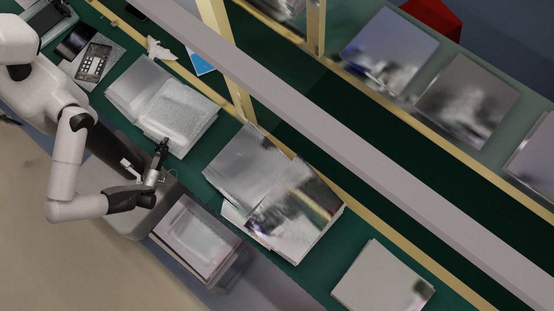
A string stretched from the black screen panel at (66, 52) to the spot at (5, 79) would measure 2.2ft.
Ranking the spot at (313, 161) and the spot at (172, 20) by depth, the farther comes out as the spot at (313, 161).
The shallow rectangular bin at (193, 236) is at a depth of 7.1ft.
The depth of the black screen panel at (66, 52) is 7.0ft.
